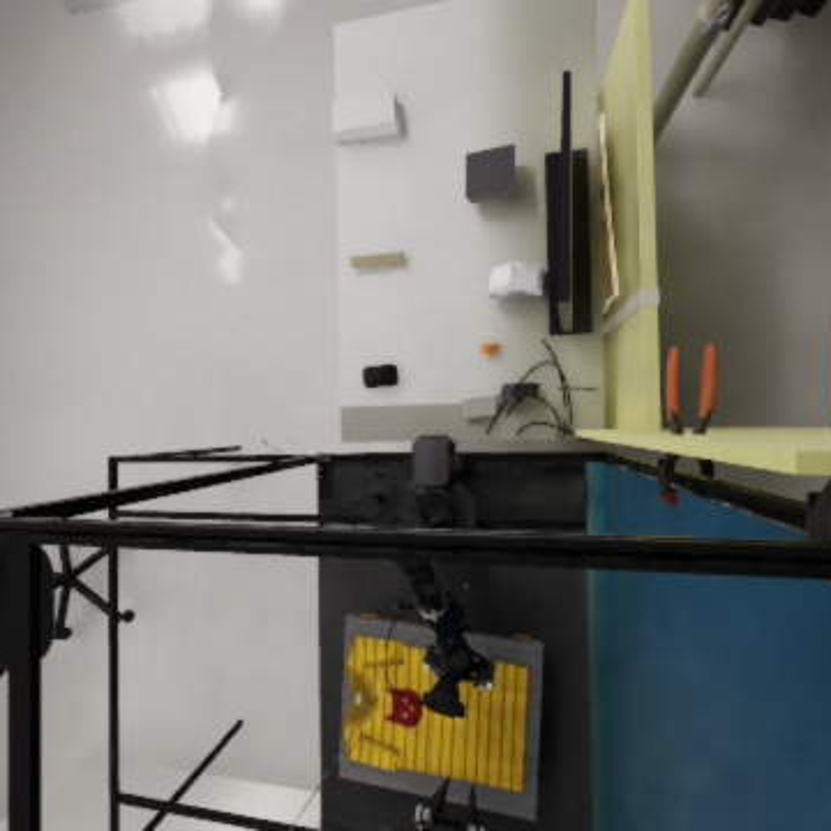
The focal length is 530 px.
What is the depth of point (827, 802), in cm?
41.5
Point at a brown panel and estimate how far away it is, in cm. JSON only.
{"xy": [612, 287], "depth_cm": 115.7}
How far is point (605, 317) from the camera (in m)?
1.403
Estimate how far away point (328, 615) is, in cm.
146.3
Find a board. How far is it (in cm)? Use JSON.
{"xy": [492, 799], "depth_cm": 125.1}
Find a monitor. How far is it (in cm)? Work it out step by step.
Position in the image: (564, 227)
Endpoints: (564, 71), (570, 334)
Size in the image = √((570 − 564)² + (334 − 71)²) = 263 px
Actual size ≈ 53.6 cm
Depth = focal length × actual size / size in the image = 530 × 53.6 / 263 = 108.0 cm
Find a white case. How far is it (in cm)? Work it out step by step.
Position in the image: (363, 111)
Endpoints: (332, 123), (398, 111)
Size in the image = √((398 − 332)² + (123 − 111)²) = 67 px
Actual size ≈ 18.0 cm
Depth = focal length × actual size / size in the image = 530 × 18.0 / 67 = 142.4 cm
